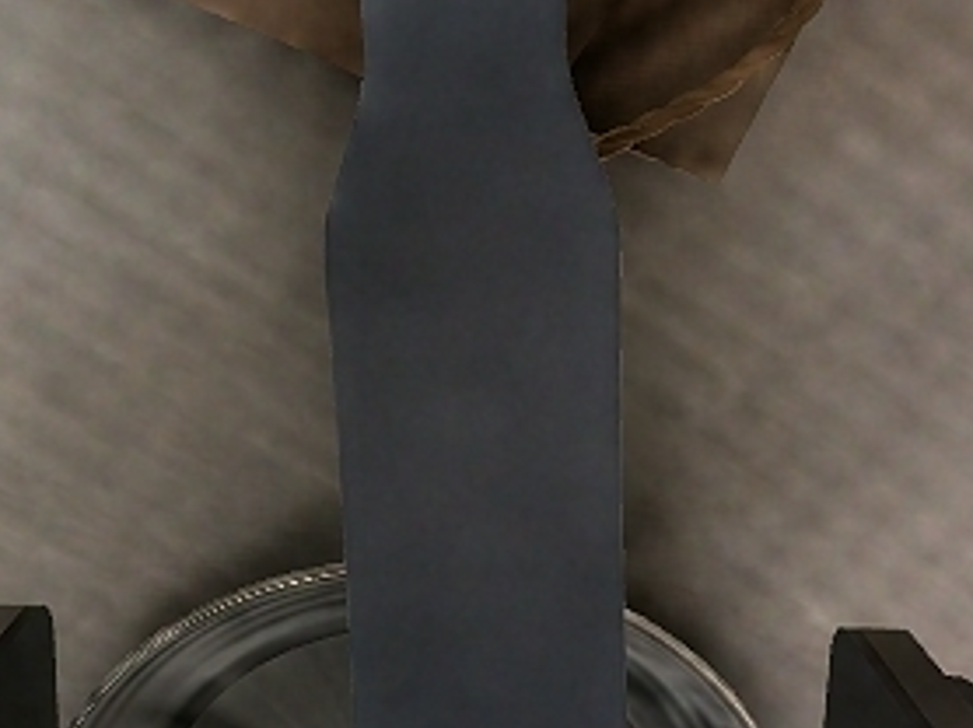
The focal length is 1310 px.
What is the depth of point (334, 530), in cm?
22.3
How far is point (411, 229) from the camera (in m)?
0.166
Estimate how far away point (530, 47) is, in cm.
15.8
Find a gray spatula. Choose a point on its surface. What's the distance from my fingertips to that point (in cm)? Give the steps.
Where the fingertips would meet: pixel (438, 672), depth ≈ 15.1 cm
Gray spatula: pixel (449, 523), depth ≈ 17.4 cm
Ahead = object depth - fingertip depth = 17.4 - 15.1 = 2.3 cm
Right of the fingertips ≈ 0.2 cm
Down from the fingertips ≈ -1.5 cm
Distance = √(ahead² + right² + down²) = √(2.3² + 0.2² + (-1.5)²) = 2.8 cm
